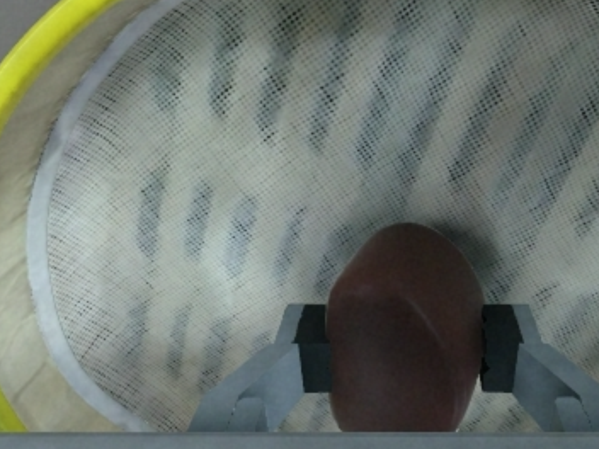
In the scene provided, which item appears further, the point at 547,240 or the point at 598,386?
the point at 547,240

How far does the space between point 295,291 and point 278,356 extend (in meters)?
0.04

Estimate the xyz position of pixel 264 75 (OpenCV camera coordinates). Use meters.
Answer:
(-0.008, -0.040, 0.124)

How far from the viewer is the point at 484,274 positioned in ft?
0.46

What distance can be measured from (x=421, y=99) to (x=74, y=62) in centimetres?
8.0

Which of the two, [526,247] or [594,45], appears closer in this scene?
[594,45]

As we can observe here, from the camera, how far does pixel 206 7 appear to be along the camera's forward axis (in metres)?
0.12

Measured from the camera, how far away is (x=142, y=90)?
0.13m

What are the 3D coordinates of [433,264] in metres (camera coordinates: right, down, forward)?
(0.035, 0.010, 0.116)

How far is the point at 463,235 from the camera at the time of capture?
13.5 centimetres

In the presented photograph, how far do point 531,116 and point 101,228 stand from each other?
132mm

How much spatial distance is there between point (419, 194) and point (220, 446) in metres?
0.08

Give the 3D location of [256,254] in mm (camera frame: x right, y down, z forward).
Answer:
(-11, 8, 154)

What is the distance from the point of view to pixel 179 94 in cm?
13.3

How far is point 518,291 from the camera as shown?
0.462ft

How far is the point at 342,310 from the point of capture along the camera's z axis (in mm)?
117

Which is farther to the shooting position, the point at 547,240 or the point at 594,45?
the point at 547,240

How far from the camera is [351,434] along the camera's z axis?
0.09m

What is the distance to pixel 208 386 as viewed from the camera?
0.19 meters

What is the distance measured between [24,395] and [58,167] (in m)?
0.07

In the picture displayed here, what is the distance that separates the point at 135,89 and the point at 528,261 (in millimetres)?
123
